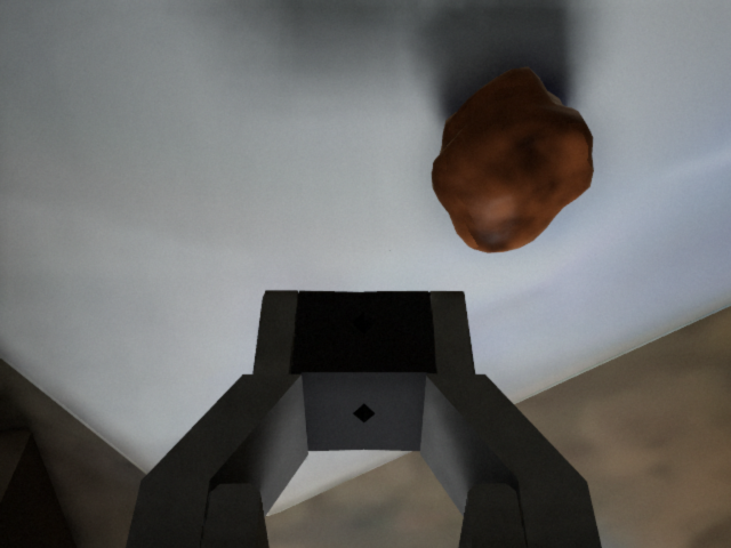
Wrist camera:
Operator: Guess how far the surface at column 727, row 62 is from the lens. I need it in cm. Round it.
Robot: 13cm
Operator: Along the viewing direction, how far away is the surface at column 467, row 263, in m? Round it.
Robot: 0.15m
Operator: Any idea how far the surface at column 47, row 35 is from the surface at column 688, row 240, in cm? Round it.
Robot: 12cm
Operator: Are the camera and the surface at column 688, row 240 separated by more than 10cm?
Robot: Yep
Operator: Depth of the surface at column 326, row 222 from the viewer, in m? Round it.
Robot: 0.15m
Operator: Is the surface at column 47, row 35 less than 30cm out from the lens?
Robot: Yep
